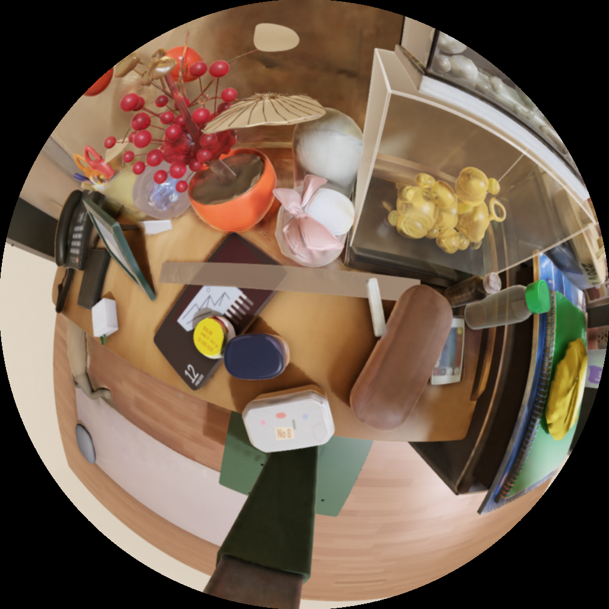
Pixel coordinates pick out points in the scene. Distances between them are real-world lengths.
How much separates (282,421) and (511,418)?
261mm

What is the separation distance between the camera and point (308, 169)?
18.2 centimetres

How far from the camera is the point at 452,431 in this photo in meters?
0.198

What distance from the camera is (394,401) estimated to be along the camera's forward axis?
0.174 meters

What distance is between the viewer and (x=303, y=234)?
16.0 cm

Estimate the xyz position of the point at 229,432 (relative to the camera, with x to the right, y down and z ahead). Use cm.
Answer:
(-29.2, 49.8, 67.7)

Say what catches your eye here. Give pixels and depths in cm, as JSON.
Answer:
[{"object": "long ruler", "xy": [254, 274], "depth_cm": 23.6}, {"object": "yellow figurine display", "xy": [412, 201], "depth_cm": 12.5}, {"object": "glasses case", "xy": [390, 370], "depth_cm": 18.1}]

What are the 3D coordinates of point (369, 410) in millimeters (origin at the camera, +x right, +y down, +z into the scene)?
(62, 101, 176)

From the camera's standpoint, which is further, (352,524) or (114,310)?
(352,524)

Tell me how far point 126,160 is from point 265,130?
21.3cm

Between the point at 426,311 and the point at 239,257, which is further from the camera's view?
the point at 239,257

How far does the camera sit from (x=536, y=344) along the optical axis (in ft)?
0.395

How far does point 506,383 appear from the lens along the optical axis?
162 mm

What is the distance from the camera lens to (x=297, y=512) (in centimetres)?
27.0

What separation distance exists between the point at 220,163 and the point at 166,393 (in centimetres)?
136.3

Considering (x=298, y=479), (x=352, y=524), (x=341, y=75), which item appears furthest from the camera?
(x=352, y=524)

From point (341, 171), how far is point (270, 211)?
122mm

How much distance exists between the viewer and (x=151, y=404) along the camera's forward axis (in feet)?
3.403
